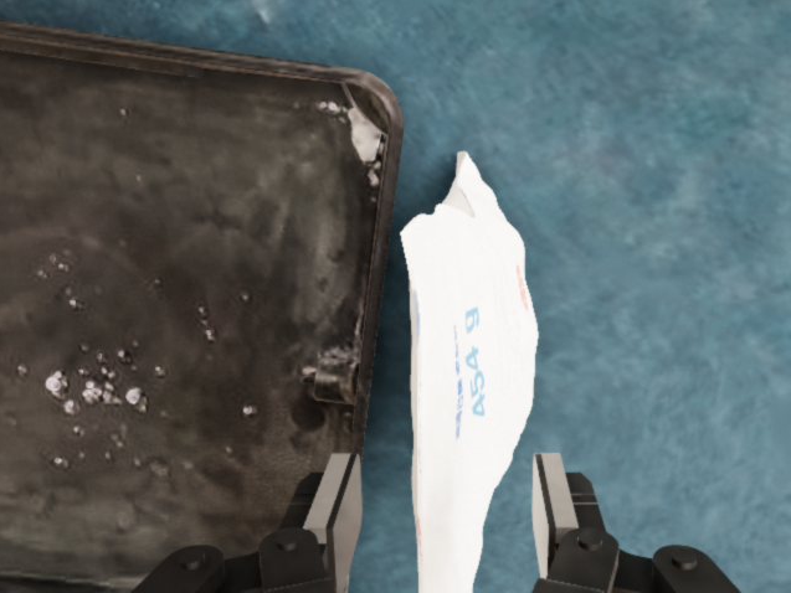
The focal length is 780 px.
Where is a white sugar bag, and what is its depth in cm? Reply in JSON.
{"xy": [455, 370], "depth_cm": 23.2}
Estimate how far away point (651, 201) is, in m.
0.35
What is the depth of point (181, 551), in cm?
16.1
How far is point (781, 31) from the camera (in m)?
0.33
